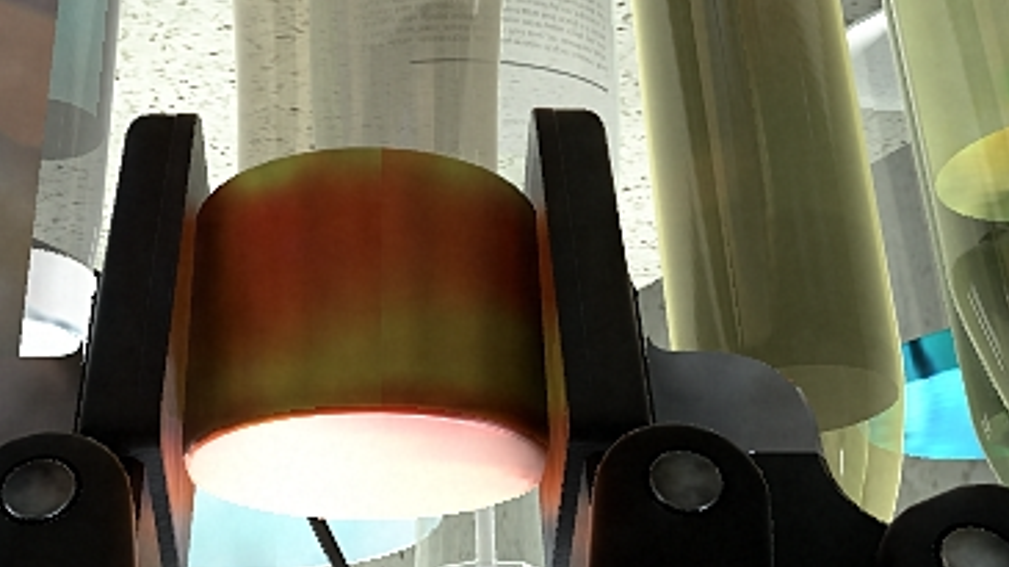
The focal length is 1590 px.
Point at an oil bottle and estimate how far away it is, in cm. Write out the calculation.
Pixel: (803, 230)
Edge pixels: (655, 224), (873, 188)
Apparent size = sqrt((873 - 655)**2 + (224 - 188)**2) = 221 px
True size ~ 6.2 cm
Depth = focal length * true size / apparent size = 1590 * 6.2 / 221 = 44.6 cm
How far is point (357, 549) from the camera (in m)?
0.854
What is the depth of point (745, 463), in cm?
10.8
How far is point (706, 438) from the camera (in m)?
0.109
